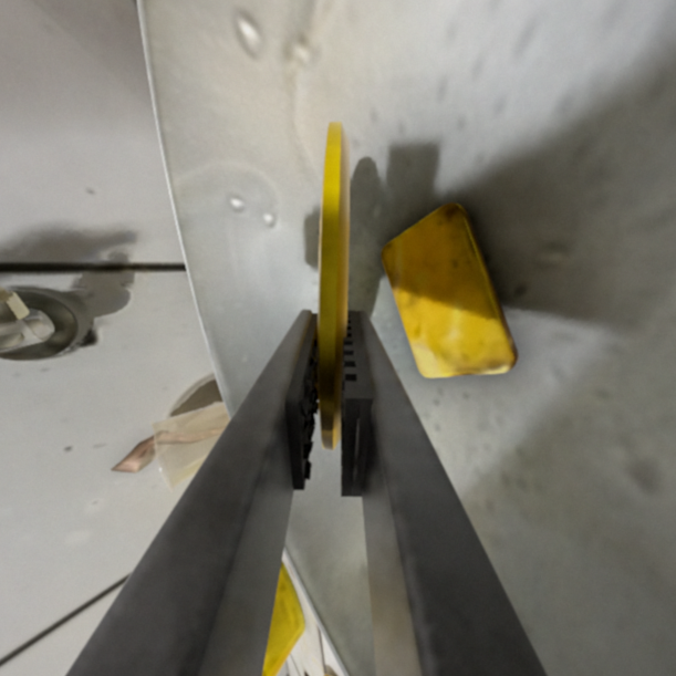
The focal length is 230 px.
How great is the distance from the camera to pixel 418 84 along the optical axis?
0.343 feet

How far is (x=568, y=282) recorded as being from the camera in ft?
0.360

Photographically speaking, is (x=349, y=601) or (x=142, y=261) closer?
(x=349, y=601)

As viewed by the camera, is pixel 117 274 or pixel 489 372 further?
pixel 117 274

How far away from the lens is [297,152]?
14.3 cm

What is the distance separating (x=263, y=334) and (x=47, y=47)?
0.260 m

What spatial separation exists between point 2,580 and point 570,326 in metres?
0.455

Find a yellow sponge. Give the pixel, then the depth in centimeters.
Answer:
(445, 262), 13.4 centimeters

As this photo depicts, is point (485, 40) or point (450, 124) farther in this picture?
point (450, 124)

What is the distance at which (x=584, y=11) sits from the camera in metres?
0.067

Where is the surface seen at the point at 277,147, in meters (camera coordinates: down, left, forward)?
(-0.122, 0.039, 0.141)

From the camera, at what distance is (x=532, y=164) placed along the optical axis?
10.2cm

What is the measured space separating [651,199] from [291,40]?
16.1cm

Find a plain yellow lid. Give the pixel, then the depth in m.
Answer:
(335, 311), 0.047 m

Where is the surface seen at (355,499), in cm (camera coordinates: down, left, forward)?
(11.6, -1.3, 16.5)

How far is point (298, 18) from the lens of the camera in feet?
0.315

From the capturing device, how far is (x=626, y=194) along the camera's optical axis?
0.272 ft

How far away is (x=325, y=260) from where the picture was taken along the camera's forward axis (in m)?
0.046

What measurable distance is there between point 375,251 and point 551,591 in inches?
7.93
